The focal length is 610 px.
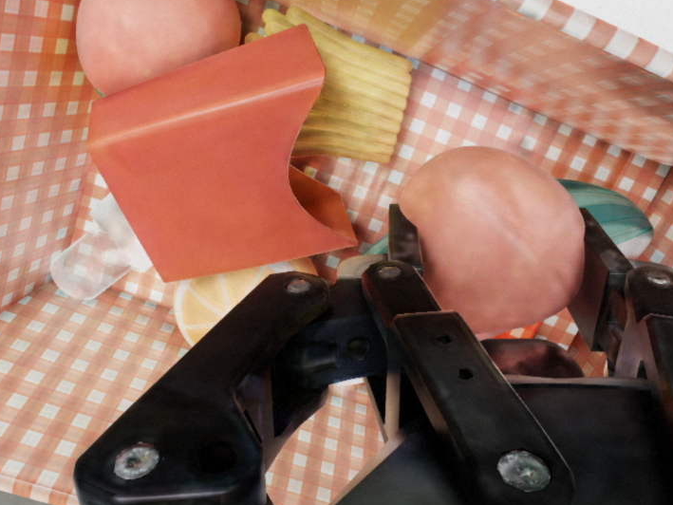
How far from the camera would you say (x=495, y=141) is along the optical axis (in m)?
0.230

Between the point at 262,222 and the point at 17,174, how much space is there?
82mm

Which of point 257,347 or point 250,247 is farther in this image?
point 250,247

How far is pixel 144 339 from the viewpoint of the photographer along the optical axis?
0.244 m

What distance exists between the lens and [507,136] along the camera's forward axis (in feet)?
0.752

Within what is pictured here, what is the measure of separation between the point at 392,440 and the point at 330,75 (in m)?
0.142

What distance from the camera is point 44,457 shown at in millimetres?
194

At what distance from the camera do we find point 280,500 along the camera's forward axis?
208 mm

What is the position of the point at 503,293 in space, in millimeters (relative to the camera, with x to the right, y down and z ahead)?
(39, 10, 141)

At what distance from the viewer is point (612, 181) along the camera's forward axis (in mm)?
233

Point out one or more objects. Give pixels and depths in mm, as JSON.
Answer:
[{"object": "red toy fruit", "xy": [465, 198], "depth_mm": 139}]

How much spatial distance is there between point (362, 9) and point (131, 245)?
0.394ft

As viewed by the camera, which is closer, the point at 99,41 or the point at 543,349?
the point at 99,41

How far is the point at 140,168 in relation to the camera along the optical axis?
0.567ft

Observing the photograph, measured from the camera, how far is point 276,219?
196mm

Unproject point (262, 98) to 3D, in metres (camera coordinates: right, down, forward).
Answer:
(-0.020, -0.041, 0.164)

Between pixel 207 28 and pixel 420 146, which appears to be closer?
pixel 207 28

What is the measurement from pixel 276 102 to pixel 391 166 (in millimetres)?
80
